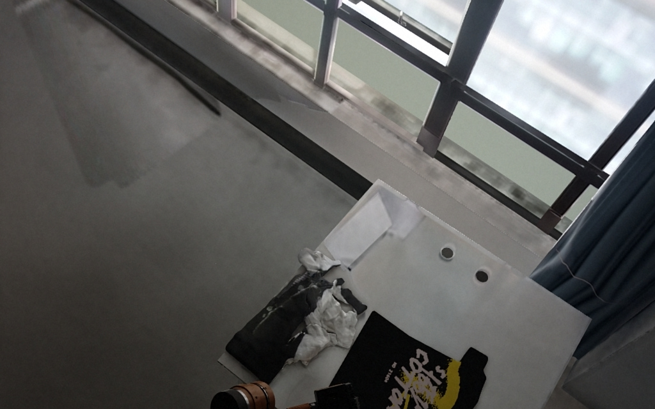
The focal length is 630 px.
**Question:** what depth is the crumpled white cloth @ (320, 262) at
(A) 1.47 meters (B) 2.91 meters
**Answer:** (B) 2.91 meters

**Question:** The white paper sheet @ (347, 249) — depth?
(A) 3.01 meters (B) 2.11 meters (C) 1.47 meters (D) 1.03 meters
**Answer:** (A) 3.01 meters

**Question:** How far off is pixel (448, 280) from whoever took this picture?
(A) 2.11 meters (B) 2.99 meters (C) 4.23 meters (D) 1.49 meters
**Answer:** (B) 2.99 meters

